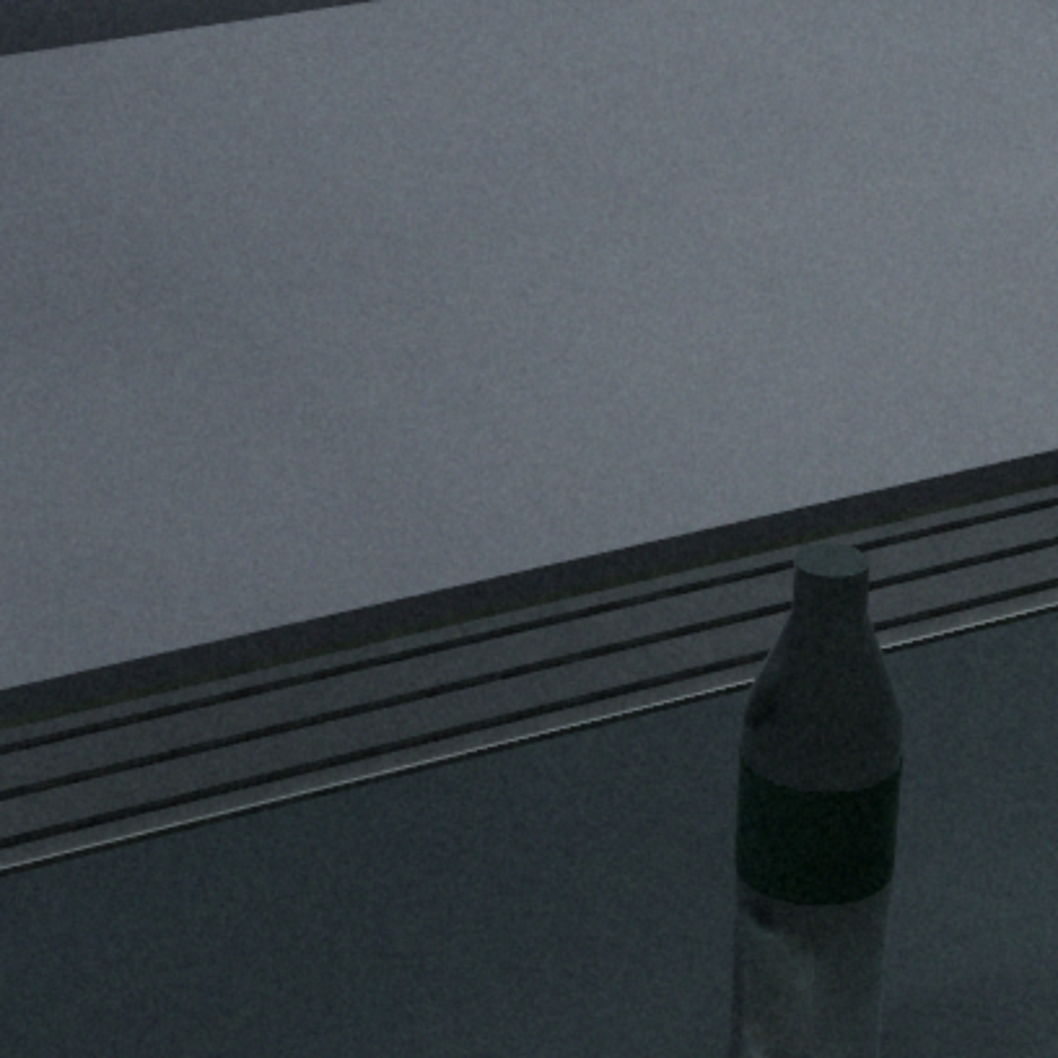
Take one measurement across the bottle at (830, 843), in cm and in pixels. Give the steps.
Real span ≈ 4.4 cm
Edge pixels: (736, 836), (897, 848)
Apparent span = √((897 - 736)² + (848 - 836)²) = 161 px
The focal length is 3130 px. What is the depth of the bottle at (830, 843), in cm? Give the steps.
Distance from the camera = focal length × real span / apparent span = 3130 × 4.4 / 161 = 85.5 cm
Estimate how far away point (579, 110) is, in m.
1.659
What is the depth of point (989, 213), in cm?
152.8
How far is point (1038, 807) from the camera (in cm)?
106.1
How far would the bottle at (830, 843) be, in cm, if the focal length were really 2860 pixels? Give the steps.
Distance from the camera = focal length × real span / apparent span = 2860 × 4.4 / 161 = 78.2 cm
